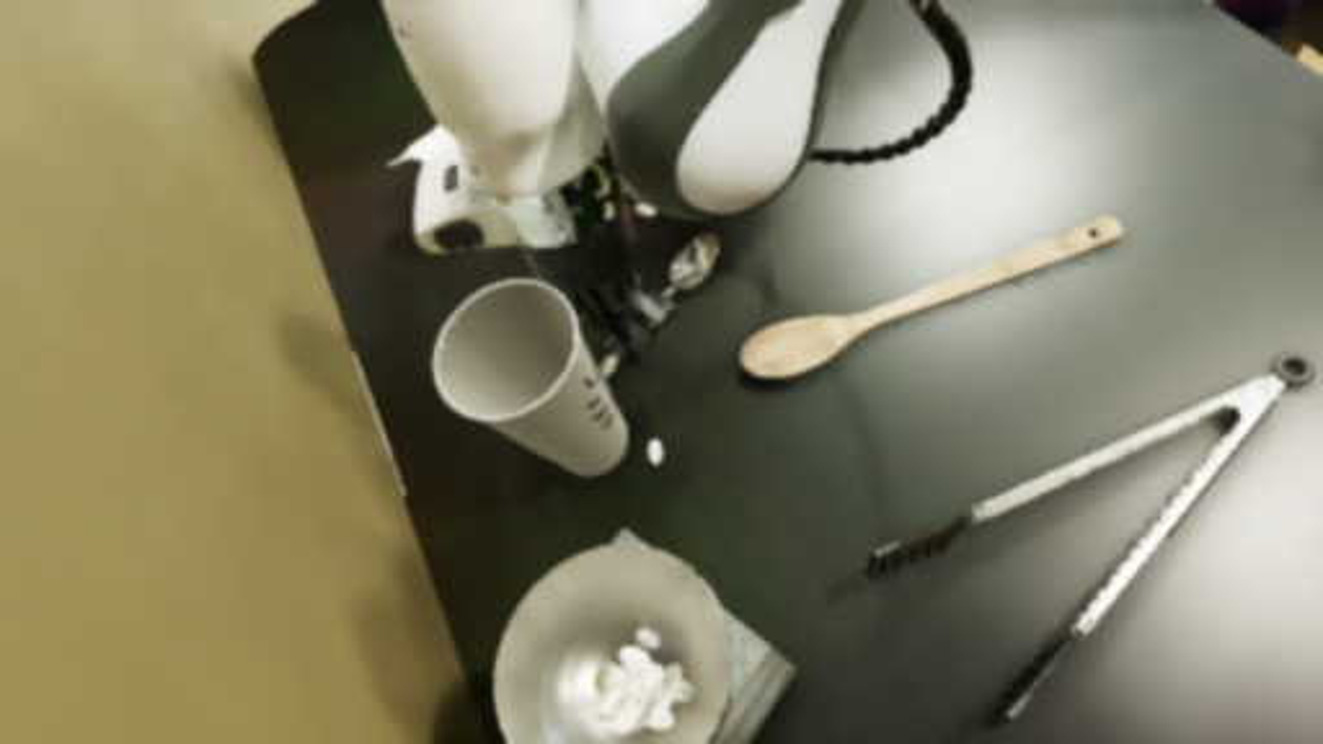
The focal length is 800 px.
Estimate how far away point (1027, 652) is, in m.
0.504
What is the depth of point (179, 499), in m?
0.399
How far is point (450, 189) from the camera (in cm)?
47.6
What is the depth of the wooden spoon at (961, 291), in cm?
59.8
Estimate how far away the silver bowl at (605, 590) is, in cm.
41.4
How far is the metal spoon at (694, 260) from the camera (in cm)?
67.9
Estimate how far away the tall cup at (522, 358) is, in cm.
56.8
